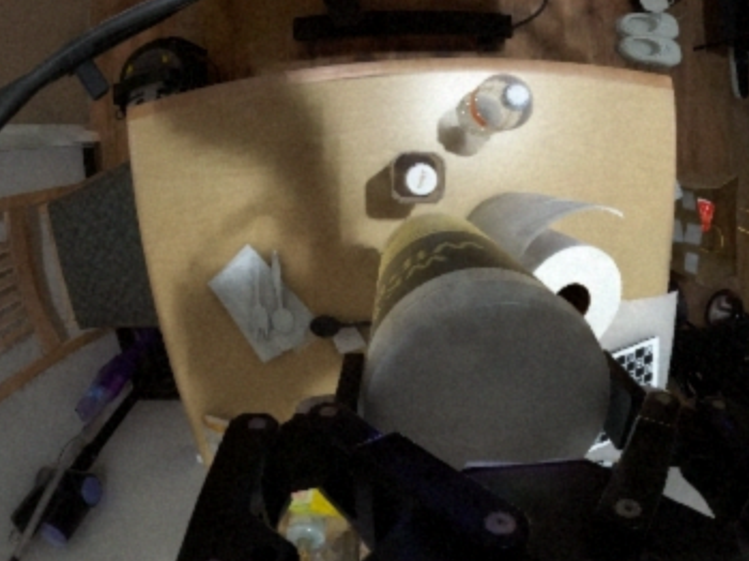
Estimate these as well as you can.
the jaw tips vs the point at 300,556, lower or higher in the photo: higher
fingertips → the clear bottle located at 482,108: 35.7 cm
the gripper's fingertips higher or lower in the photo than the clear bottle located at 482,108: lower
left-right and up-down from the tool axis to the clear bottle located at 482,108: 6.1 cm right; 13.8 cm up
